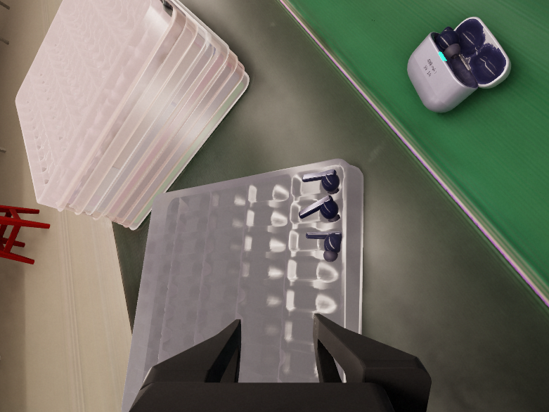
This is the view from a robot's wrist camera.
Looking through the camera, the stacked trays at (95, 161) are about 35.7 cm away.
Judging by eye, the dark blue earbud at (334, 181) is 27.2 cm from the camera.
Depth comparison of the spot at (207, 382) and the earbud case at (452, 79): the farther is the earbud case at (452, 79).
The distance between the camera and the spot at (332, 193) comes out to 27.7 cm.
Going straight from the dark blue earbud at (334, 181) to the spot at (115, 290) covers 183.4 cm.
